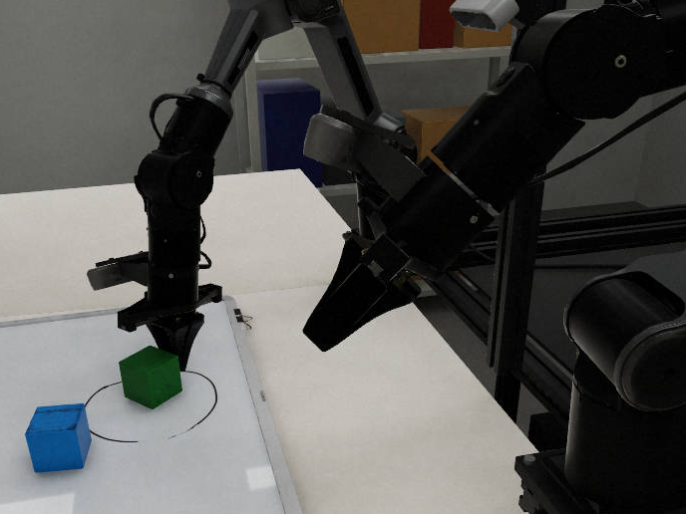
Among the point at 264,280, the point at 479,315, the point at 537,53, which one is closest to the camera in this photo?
the point at 537,53

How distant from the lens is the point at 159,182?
71.2 centimetres

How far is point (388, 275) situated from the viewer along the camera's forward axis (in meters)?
0.371

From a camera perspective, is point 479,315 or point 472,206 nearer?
point 472,206

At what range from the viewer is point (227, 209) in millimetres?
1492

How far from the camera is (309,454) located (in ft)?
2.313

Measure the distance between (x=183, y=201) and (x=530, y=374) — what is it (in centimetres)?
43.2

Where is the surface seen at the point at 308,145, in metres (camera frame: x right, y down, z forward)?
(-0.020, -0.061, 0.394)

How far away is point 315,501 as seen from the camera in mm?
639

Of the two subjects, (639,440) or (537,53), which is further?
(639,440)

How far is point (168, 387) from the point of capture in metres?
0.770

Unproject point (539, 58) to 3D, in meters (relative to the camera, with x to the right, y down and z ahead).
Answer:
(0.107, -0.108, 0.396)

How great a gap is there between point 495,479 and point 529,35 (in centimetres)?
42.8

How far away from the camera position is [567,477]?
1.719 ft

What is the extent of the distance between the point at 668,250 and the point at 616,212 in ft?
0.419

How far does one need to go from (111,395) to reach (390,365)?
344mm

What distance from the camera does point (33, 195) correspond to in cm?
161.8

